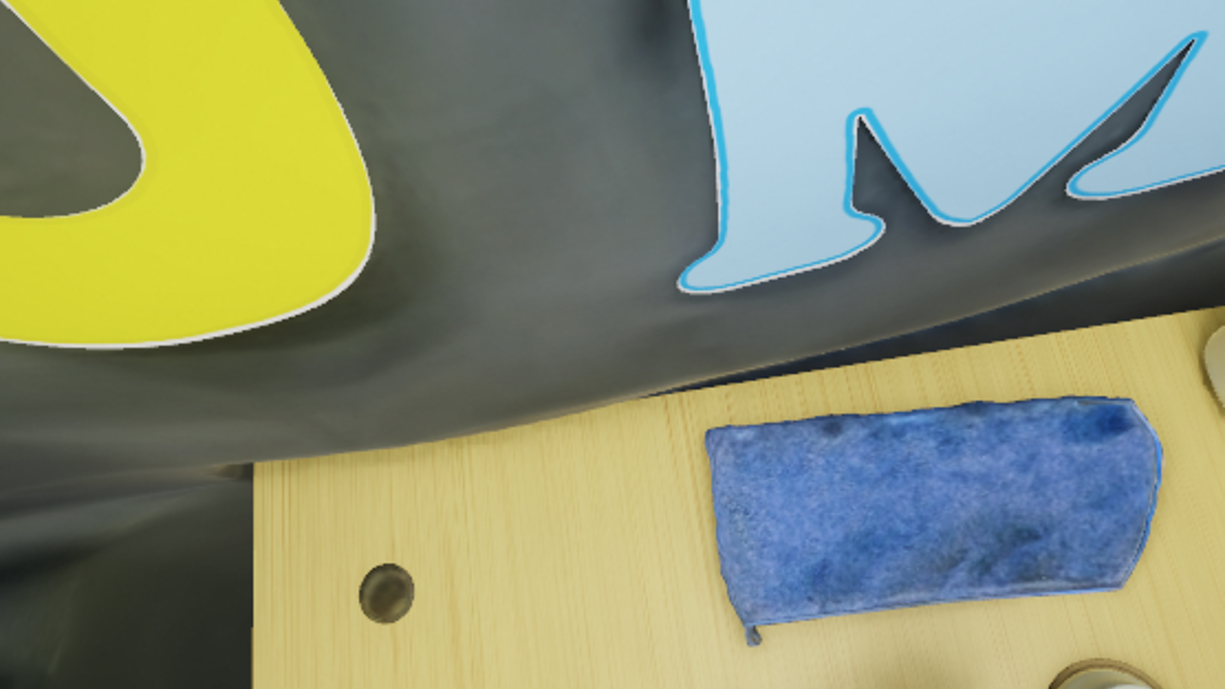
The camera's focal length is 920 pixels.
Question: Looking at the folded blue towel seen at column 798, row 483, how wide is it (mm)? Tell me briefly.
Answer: Around 171 mm across.

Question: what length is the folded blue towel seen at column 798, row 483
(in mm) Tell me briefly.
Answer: I'd guess 375 mm.

